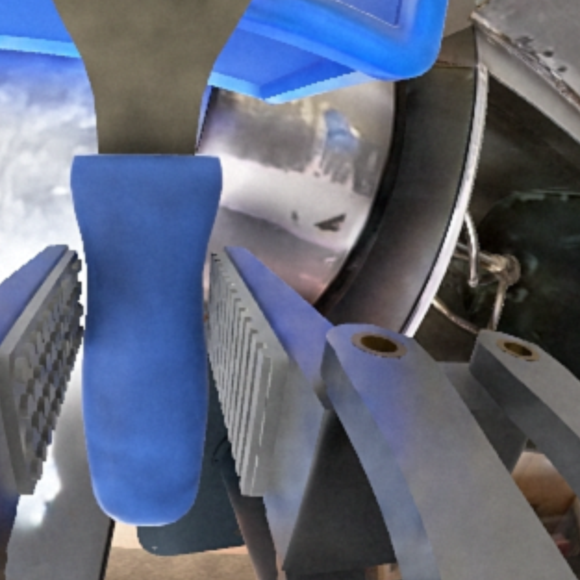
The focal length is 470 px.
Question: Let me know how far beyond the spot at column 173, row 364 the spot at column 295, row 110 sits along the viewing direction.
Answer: ~233 millimetres

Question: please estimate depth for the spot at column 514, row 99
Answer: ~416 millimetres

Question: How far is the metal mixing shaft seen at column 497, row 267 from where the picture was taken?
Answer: ~668 millimetres

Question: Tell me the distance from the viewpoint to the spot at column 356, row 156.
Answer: ~356 millimetres

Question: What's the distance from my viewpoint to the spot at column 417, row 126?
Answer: ~377 millimetres

